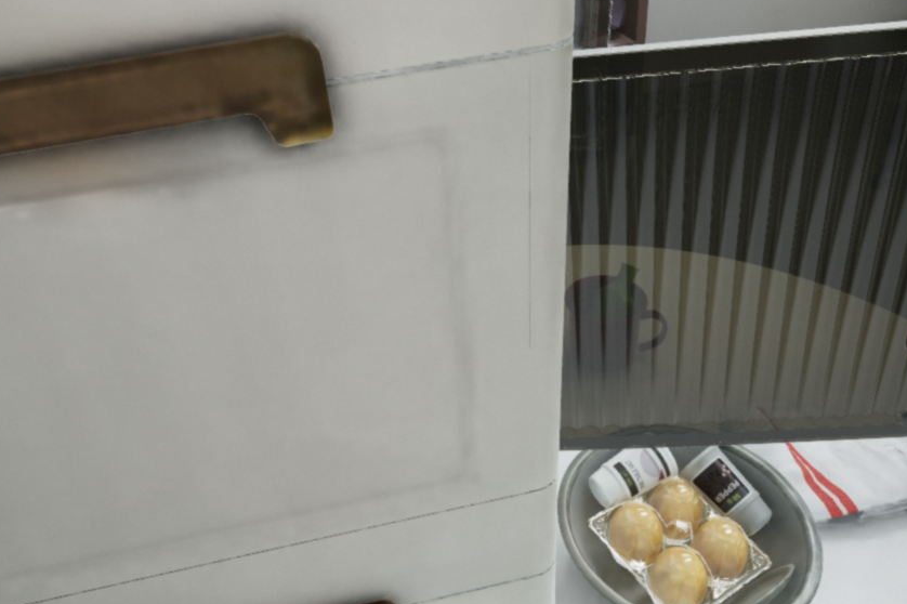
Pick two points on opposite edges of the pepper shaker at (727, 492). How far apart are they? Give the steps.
True size: about 3.7 cm
Edges: (712, 508), (743, 477)
Size in pixels = sqrt((743 - 712)^2 + (508 - 477)^2) = 44 px
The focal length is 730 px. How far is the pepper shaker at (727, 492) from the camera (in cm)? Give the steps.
Depth = focal length * true size / size in pixels = 730 * 3.7 / 44 = 61.4 cm
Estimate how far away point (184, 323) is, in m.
0.246
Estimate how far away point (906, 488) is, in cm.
65.2
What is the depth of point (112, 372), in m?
0.251
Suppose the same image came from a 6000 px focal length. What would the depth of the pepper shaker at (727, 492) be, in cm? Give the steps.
Depth = focal length * true size / size in pixels = 6000 * 3.7 / 44 = 504.5 cm
